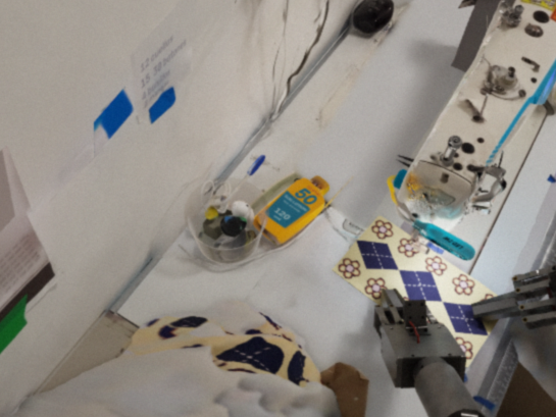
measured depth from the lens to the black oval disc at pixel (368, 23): 46.6 inches
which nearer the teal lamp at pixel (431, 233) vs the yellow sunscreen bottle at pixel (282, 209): The teal lamp
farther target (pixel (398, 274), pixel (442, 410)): Pixel (398, 274)
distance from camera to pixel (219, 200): 36.2 inches
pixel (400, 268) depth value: 36.5 inches
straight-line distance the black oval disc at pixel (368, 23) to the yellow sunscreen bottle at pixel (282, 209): 18.2 inches
